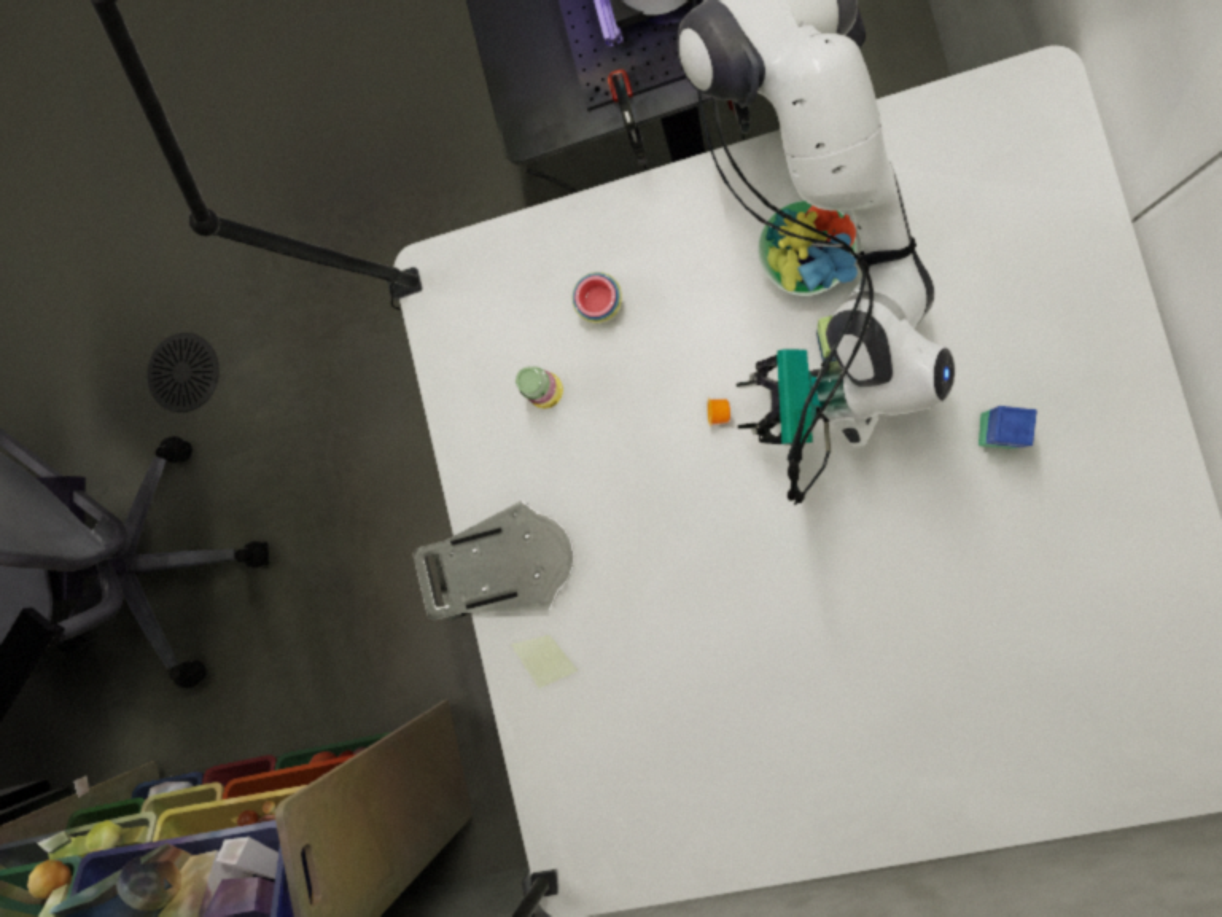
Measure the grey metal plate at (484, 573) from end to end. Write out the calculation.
True size ~ 29.0 cm
Endpoints: (415, 568), (575, 552)
Size in the image = sqrt((575 - 415)**2 + (568 - 552)**2) = 161 px
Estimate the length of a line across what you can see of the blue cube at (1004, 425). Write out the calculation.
True size ~ 6.4 cm
Endpoints: (988, 424), (1033, 429)
Size in the image = sqrt((1033 - 988)**2 + (429 - 424)**2) = 45 px
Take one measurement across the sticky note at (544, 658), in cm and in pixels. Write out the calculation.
True size ~ 8.3 cm
Endpoints: (531, 638), (558, 679)
Size in the image = sqrt((558 - 531)**2 + (679 - 638)**2) = 49 px
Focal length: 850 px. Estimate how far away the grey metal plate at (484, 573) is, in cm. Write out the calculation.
Depth = focal length * true size / size in the image = 850 * 29.0 / 161 = 153.1 cm
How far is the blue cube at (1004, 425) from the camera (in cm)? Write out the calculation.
Depth = focal length * true size / size in the image = 850 * 6.4 / 45 = 120.9 cm
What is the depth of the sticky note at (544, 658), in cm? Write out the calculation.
Depth = focal length * true size / size in the image = 850 * 8.3 / 49 = 144.0 cm
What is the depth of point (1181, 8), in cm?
109.3
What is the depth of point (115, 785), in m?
2.12
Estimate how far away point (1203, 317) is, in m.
1.22
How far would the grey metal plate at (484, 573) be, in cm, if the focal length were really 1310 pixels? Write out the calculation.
Depth = focal length * true size / size in the image = 1310 * 29.0 / 161 = 236.0 cm
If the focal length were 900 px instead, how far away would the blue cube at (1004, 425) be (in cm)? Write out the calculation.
Depth = focal length * true size / size in the image = 900 * 6.4 / 45 = 128.0 cm
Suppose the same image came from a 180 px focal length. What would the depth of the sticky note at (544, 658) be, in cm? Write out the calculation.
Depth = focal length * true size / size in the image = 180 * 8.3 / 49 = 30.5 cm
